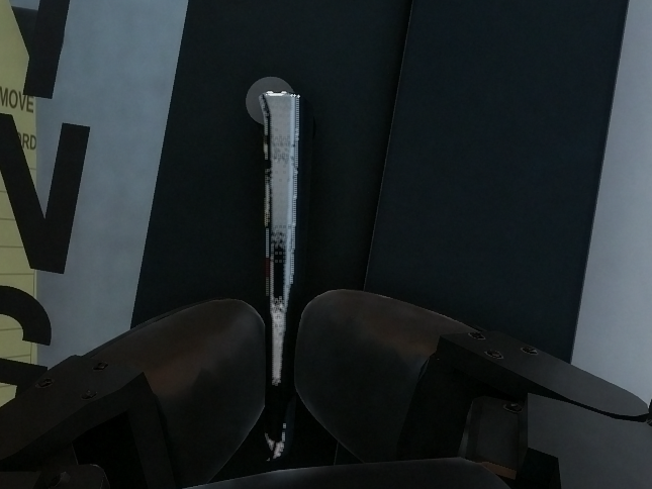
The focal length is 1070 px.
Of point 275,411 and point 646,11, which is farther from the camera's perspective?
point 646,11

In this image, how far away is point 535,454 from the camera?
0.355ft

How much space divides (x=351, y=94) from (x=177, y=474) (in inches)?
2.98

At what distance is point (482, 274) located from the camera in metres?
0.175

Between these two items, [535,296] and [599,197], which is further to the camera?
[599,197]

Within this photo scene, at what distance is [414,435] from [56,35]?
0.102 meters

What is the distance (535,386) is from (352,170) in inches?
2.63

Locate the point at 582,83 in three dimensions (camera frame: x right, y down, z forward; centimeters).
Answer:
(4.2, -2.6, 17.6)

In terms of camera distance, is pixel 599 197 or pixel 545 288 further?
pixel 599 197

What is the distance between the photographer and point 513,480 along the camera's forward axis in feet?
0.361

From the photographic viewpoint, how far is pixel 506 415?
0.127 metres

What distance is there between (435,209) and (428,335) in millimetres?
37

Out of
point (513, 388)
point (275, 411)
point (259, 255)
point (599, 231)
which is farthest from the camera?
point (599, 231)

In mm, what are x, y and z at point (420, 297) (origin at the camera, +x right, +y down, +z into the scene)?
(16, 9, 177)

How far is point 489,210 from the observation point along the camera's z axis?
0.176 meters

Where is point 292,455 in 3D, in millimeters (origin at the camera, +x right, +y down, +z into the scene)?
(-6, 36, 184)

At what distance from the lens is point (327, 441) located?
0.184 meters

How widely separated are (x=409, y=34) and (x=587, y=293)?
7.2 centimetres

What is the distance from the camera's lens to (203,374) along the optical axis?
148 mm

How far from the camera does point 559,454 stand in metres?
0.109

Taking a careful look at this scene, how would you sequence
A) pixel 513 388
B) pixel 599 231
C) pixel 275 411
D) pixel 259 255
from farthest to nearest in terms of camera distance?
pixel 599 231, pixel 259 255, pixel 275 411, pixel 513 388

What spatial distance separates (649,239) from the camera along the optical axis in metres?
0.219
